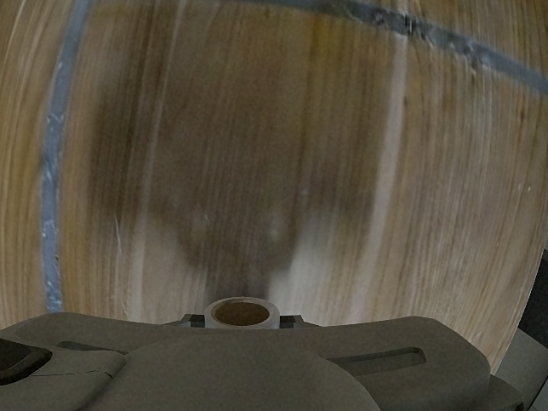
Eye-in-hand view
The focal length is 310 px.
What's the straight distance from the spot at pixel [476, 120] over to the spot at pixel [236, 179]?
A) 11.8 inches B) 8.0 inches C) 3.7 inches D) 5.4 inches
B) 8.0 inches
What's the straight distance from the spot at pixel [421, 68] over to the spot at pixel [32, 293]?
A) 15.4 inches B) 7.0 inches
A) 15.4 inches
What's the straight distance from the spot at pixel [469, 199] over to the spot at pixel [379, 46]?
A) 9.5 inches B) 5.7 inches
B) 5.7 inches
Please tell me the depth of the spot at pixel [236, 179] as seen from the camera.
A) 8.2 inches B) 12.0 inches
A) 8.2 inches
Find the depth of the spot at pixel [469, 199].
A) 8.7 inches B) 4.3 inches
A) 8.7 inches
